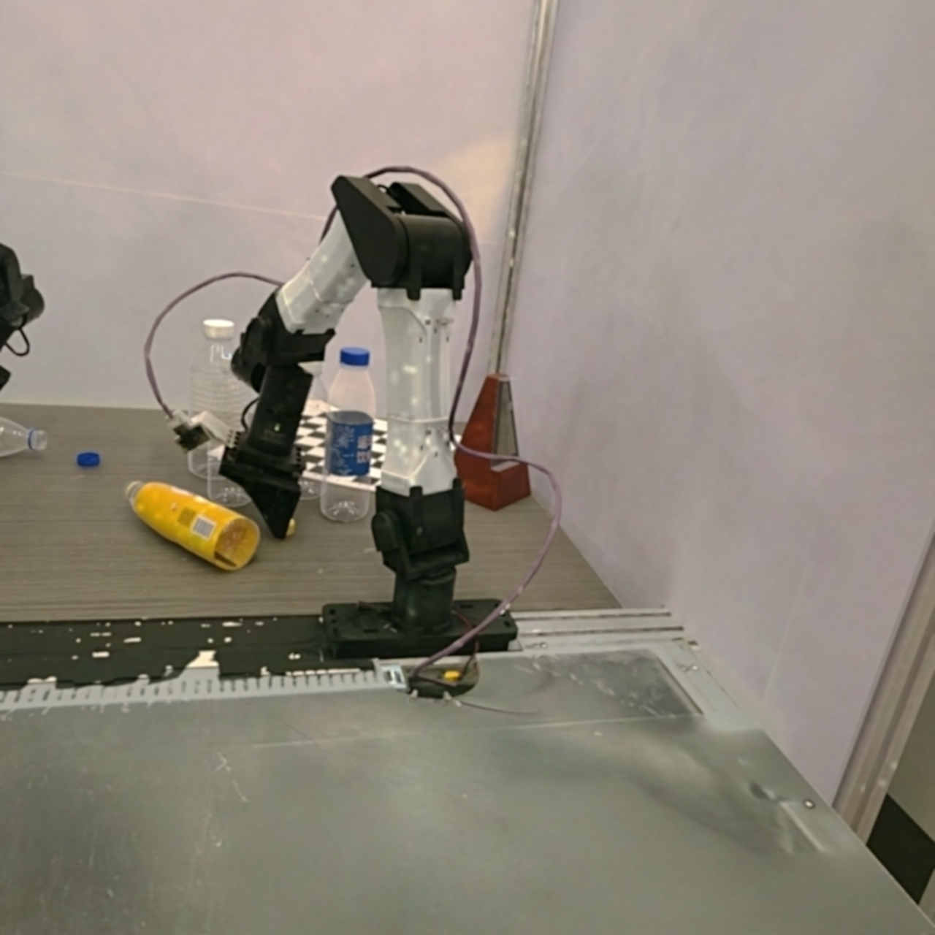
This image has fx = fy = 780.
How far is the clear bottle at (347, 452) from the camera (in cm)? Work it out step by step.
Physical size ≈ 21.4 cm
Endpoints: (344, 520), (353, 363)
Size in the image = √((353 − 344)² + (520 − 363)²) = 157 px
Distance = focal length × physical size / size in the image = 780 × 21.4 / 157 = 106.3 cm
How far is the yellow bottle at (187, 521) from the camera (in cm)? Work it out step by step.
Physical size ≈ 6.0 cm
Endpoints: (177, 542), (200, 496)
Size in the image = √((200 − 177)² + (542 − 496)²) = 51 px
Distance = focal length × physical size / size in the image = 780 × 6.0 / 51 = 91.8 cm
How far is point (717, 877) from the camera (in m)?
0.572
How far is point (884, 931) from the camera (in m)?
0.546
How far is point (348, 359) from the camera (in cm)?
99.2
